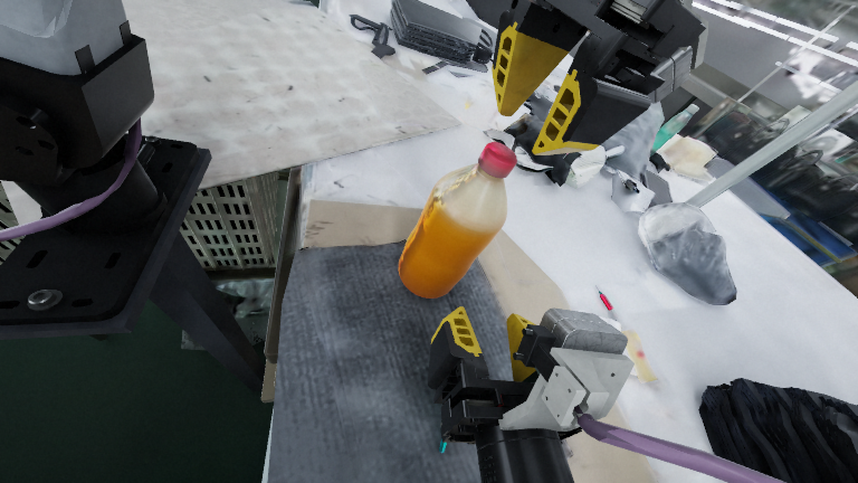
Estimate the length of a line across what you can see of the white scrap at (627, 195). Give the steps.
True size: about 9.1 cm
Endpoints: (620, 208), (637, 181)
Size in the image = sqrt((637 - 620)^2 + (208 - 181)^2) = 32 px
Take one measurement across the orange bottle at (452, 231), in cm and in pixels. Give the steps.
True size: about 7.9 cm
Endpoints: (421, 213), (483, 250)
Size in the image = sqrt((483 - 421)^2 + (250 - 213)^2) = 72 px
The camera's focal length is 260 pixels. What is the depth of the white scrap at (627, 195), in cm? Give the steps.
Distance from the camera = focal length * true size / size in the image = 260 * 9.1 / 32 = 73.9 cm
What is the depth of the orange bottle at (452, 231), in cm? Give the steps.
Distance from the camera = focal length * true size / size in the image = 260 * 7.9 / 72 = 28.5 cm
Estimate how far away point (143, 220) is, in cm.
22.2
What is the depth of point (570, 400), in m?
0.113
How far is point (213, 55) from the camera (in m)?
0.564
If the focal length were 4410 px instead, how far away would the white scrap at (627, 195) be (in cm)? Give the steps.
Distance from the camera = focal length * true size / size in the image = 4410 * 9.1 / 32 = 1254.1 cm
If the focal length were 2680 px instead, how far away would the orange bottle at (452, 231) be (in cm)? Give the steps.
Distance from the camera = focal length * true size / size in the image = 2680 * 7.9 / 72 = 294.1 cm
